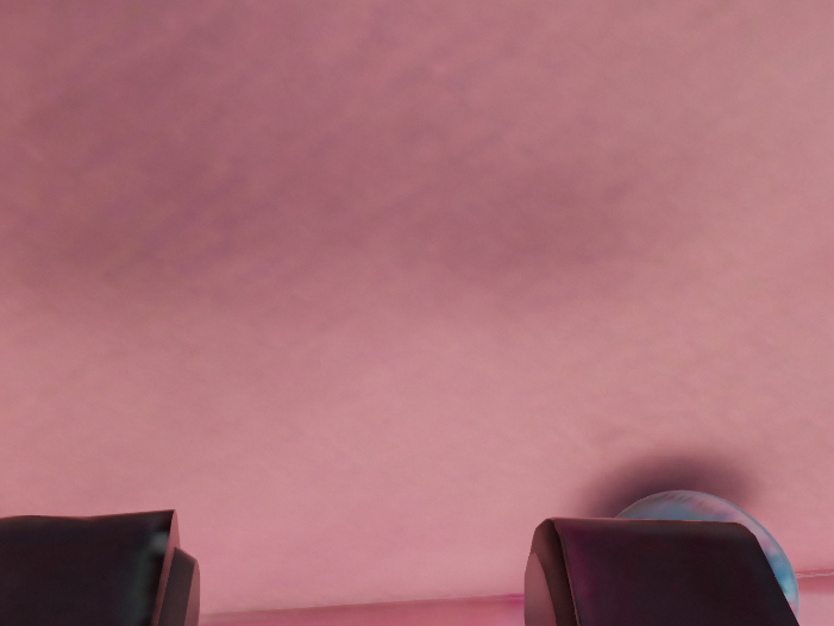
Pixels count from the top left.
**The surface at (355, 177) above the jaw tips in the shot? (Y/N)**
Y.

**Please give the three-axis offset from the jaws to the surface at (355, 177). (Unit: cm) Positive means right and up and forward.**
0, 4, 5

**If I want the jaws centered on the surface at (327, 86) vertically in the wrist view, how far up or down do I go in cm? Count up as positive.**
5

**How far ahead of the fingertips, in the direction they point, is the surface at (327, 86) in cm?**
4

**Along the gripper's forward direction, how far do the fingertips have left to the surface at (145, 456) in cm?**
6

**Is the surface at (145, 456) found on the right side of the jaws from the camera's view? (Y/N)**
N.

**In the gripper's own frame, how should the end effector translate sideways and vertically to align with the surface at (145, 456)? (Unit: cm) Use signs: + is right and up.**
-5, -3

